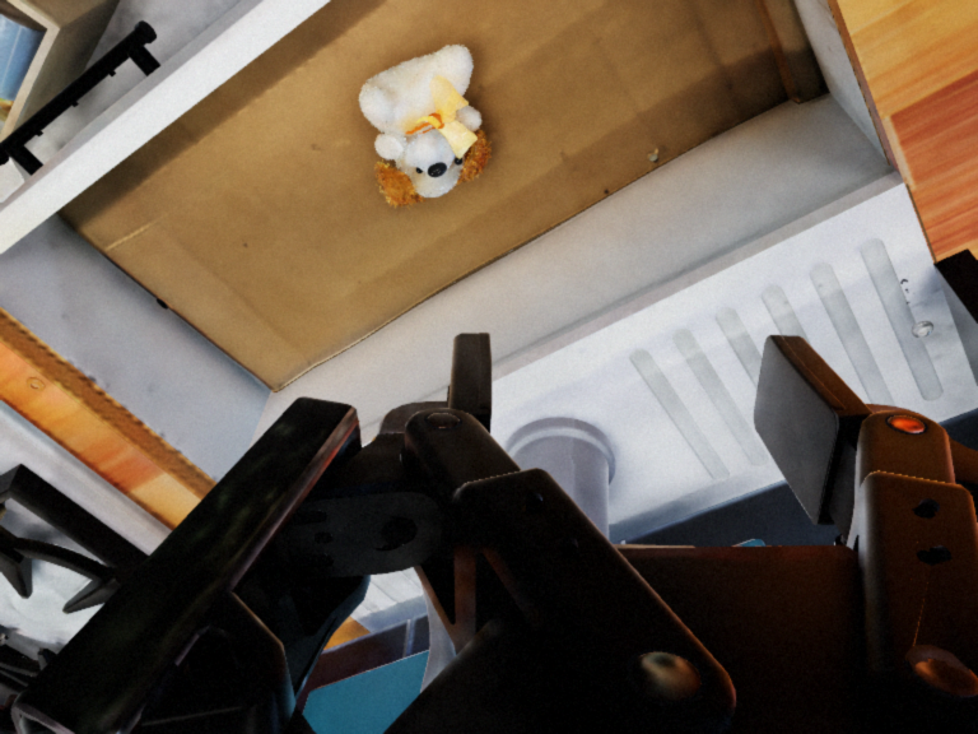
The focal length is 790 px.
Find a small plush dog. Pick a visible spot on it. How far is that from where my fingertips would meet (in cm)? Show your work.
Where the fingertips would meet: at (620, 367), depth ≈ 17.0 cm
Small plush dog: at (414, 88), depth ≈ 31.5 cm
Ahead = object depth - fingertip depth = 31.5 - 17.0 = 14.5 cm
Right of the fingertips ≈ -5.8 cm
Down from the fingertips ≈ -11.1 cm
Total distance = √(ahead² + right² + down²) = √(14.5² + (-5.8)² + (-11.1)²) = 19.2 cm
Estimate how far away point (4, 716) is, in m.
0.459
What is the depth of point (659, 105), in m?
0.353
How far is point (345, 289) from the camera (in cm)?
41.1
